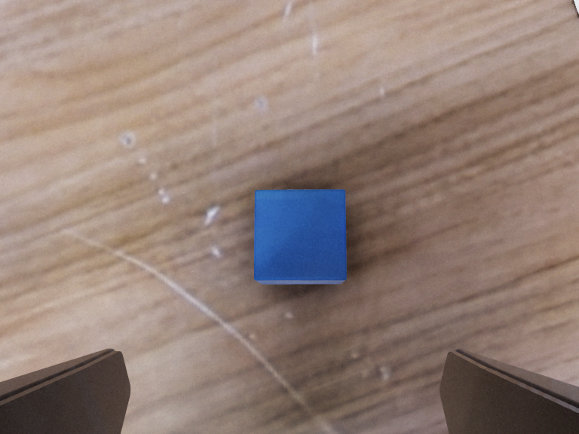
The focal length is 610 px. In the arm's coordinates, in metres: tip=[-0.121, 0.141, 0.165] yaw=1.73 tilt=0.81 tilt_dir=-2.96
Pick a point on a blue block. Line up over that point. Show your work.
Blue block: pixel (315, 248)
Spot straight below the gripper: (294, 344)
Gap right in the picture: about 0.006 m
Gap up in the picture: about 0.027 m
Picture right, in the arm's axes = (cos(yaw), sin(yaw)) = (cos(1.73), sin(1.73)) = (-0.159, 0.987)
Picture up, in the arm's axes = (-sin(yaw), cos(yaw)) = (-0.987, -0.159)
Move = gap right * picture right + gap up * picture up = 0.006 * (-0.159, 0.987) + 0.027 * (-0.987, -0.159) = (-0.028, 0.002) m
Target = tip + move = (-0.121, 0.141) + (-0.028, 0.002) = (-0.149, 0.143) m
Length of the move = sqrt((-0.028)^2 + 0.002^2) = 0.028 m
Lined up to begin with (within 0.02 m)? 0.028 >= 0.02, so no
